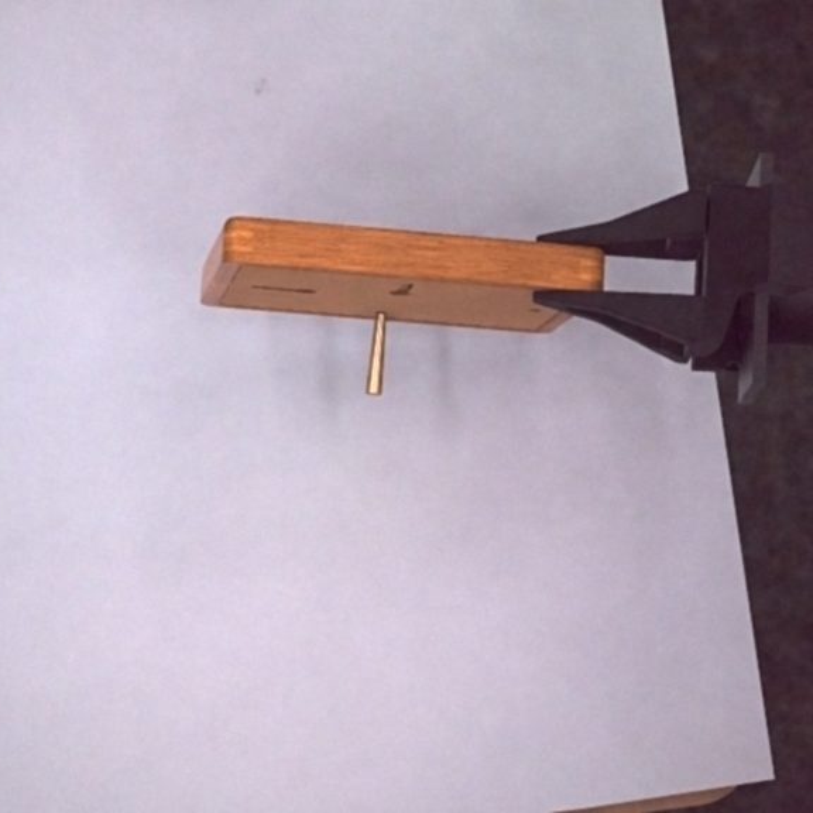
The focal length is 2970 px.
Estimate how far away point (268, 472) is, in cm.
147.4
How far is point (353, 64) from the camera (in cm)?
148.1
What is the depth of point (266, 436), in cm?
147.4
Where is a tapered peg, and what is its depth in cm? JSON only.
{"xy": [378, 339], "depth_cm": 140.4}
